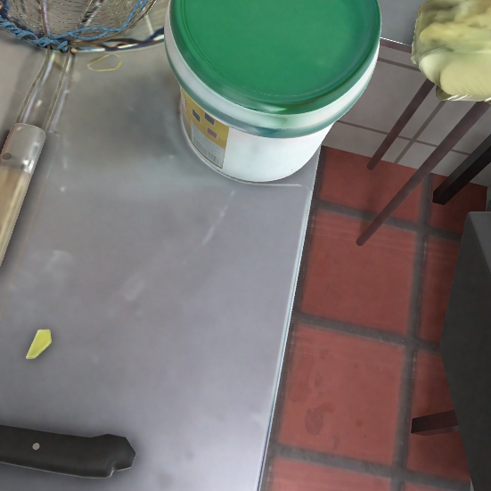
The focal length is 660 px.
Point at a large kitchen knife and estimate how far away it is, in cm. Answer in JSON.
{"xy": [77, 456], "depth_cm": 44.1}
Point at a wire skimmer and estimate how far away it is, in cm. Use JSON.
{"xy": [25, 160], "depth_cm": 51.5}
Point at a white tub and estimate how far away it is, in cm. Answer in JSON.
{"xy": [218, 135], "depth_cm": 49.8}
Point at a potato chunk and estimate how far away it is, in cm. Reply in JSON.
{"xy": [43, 338], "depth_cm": 47.8}
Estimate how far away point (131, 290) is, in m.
0.508
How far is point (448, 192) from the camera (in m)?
1.535
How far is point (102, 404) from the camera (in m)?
0.474
